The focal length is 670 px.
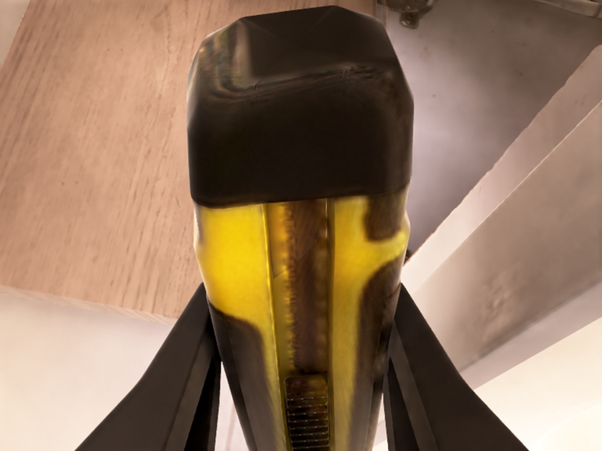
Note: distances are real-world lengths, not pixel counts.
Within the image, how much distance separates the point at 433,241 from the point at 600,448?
0.443ft

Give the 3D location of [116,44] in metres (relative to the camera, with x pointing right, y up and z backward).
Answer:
(-0.125, 0.123, -0.455)

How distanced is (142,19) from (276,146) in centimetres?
42.2

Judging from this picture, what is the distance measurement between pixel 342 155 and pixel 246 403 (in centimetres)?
6.6

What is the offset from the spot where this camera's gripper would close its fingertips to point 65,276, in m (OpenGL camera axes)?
(-0.130, -0.013, -0.233)

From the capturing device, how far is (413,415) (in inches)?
4.18

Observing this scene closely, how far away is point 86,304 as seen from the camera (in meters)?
0.37

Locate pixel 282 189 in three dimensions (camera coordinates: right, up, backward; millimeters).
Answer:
(-3, 5, -92)

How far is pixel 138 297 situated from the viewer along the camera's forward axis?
376 millimetres

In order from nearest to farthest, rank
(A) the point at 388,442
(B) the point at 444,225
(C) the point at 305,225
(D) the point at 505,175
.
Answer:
(C) the point at 305,225
(A) the point at 388,442
(D) the point at 505,175
(B) the point at 444,225

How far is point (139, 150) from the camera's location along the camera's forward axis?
42.0 cm

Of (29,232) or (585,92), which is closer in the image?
(585,92)

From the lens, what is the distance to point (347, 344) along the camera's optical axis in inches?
4.77

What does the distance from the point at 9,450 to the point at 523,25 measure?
51.9 centimetres

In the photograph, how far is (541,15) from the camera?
1.994 ft

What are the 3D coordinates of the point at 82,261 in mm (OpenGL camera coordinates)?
(-123, -20, -378)

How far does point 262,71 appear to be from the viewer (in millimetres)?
82

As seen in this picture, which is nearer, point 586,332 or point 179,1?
point 586,332

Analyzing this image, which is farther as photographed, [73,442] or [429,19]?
[429,19]

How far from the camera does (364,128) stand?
84mm

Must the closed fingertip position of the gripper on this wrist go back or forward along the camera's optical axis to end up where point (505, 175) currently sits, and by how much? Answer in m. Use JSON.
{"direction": "forward", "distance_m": 0.065}

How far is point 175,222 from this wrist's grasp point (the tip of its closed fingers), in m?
0.27

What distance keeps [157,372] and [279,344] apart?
2.7cm

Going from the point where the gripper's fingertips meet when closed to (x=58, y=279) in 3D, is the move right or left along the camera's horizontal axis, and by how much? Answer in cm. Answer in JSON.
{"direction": "left", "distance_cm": 13.3}

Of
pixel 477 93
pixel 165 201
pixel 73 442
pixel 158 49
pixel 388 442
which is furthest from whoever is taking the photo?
pixel 477 93

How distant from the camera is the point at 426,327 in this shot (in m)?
0.12

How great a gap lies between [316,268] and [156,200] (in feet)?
1.02
